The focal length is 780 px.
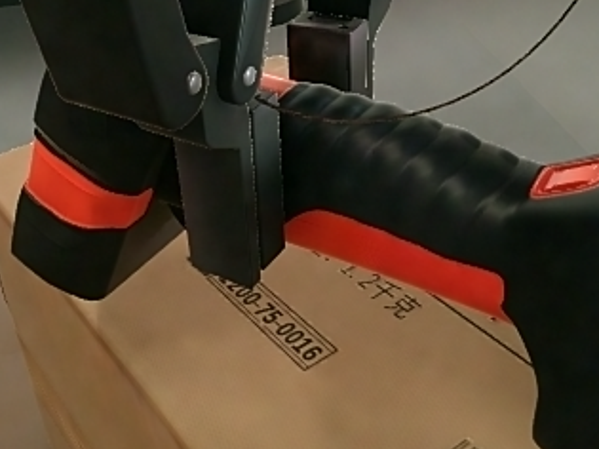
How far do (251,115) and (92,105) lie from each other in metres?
0.04

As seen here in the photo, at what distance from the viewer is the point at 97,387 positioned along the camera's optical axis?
0.32 m

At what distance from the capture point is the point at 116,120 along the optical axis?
0.616ft

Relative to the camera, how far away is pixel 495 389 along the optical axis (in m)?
0.26

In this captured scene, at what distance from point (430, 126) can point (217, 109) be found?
54mm

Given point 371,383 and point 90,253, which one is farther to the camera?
point 371,383

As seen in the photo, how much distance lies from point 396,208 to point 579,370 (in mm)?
49

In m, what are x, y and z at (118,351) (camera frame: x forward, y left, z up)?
(0.276, 0.064, -0.045)

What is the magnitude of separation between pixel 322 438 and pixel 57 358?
0.564 ft

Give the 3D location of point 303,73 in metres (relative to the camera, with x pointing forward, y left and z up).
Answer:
(0.210, -0.001, 0.041)

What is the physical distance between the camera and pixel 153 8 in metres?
0.12

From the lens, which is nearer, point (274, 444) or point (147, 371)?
point (274, 444)

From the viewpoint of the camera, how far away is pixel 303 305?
0.29 metres

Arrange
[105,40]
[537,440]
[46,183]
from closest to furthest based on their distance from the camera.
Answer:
[105,40], [537,440], [46,183]

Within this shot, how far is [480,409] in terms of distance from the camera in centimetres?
25.2

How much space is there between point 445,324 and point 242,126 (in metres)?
0.14

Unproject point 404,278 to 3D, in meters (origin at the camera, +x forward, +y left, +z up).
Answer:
(0.191, -0.025, -0.013)

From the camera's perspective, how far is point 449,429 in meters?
0.25

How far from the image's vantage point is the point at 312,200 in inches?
7.47

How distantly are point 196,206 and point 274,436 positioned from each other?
0.305 ft

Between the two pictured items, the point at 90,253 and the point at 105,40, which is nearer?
the point at 105,40

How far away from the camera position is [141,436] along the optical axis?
286 millimetres

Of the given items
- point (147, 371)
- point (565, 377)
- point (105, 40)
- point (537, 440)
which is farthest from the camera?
point (147, 371)
